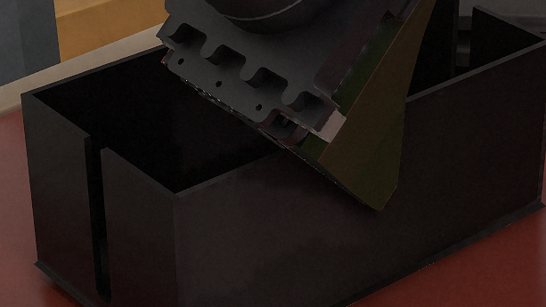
(1) Give me the range from the camera to point 504,250.
Solution: about 58.5 cm
(2) Give me the direct distance from point 331,36 to point 28,35.
Solution: about 64.1 cm
(3) Can you tell me whether point 90,40 or point 229,53 is closer to the camera?
Solution: point 229,53
(4) Point 184,40 or point 28,35, which one's closer?
Solution: point 184,40
(5) Say the depth of point 331,36.
Solution: about 45.1 cm
(6) distance from camera to point 170,205?
Solution: about 48.3 cm
(7) How far does point 90,40 sit from point 170,205?
Solution: about 124.8 cm
